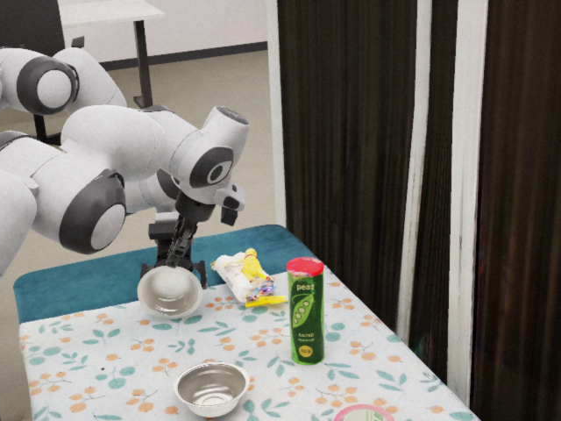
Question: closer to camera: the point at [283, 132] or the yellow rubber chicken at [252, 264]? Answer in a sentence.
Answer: The yellow rubber chicken at [252, 264] is closer to the camera.

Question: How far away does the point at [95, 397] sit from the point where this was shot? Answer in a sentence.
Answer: I'd say 1.44 m.

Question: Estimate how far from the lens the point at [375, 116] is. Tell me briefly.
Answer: Close to 2.07 m.

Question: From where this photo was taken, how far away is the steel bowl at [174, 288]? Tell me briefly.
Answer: Maybe 1.68 m.

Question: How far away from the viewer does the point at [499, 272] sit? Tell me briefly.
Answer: Looks like 1.55 m.

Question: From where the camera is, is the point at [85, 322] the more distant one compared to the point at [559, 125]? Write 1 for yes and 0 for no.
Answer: 1

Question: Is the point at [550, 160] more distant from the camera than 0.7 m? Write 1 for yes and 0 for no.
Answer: 1

